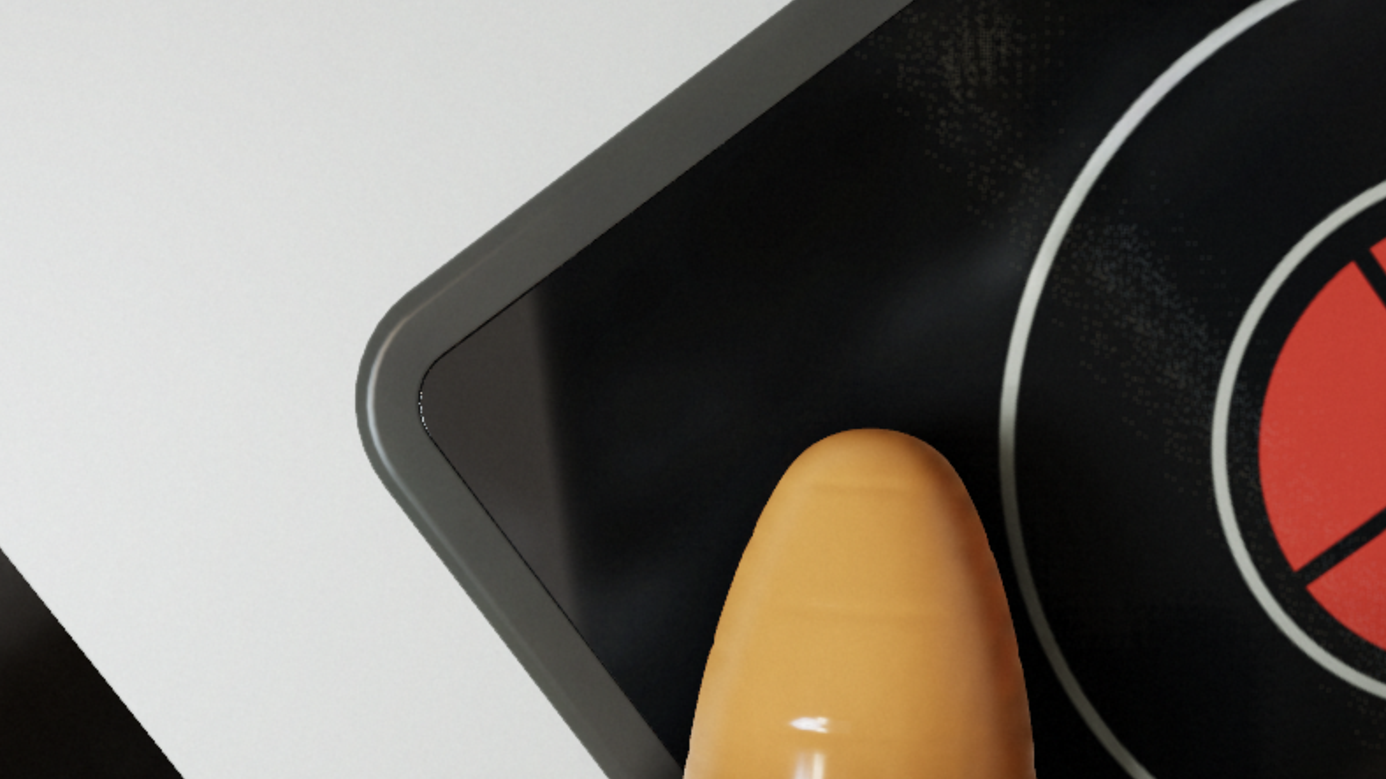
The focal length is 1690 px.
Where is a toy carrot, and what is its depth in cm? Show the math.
Location: (868, 695)
Edges: (707, 662), (1019, 662)
Apparent size = 1019 - 707 = 312 px
Actual size: about 3.0 cm
Depth = focal length * actual size / apparent size = 1690 * 3.0 / 312 = 16.2 cm
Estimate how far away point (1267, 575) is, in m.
0.186
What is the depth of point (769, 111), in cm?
18.0
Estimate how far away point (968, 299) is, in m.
0.183
